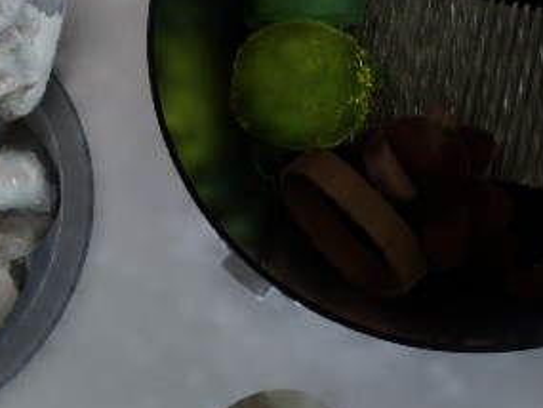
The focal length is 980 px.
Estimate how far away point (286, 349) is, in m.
0.336
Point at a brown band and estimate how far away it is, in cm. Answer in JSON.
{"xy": [330, 246], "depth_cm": 29.4}
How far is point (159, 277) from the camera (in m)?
0.343
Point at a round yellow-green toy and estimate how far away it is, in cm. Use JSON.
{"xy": [288, 63], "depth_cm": 28.7}
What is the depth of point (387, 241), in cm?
27.5
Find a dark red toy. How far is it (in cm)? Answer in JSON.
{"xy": [456, 222], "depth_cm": 27.8}
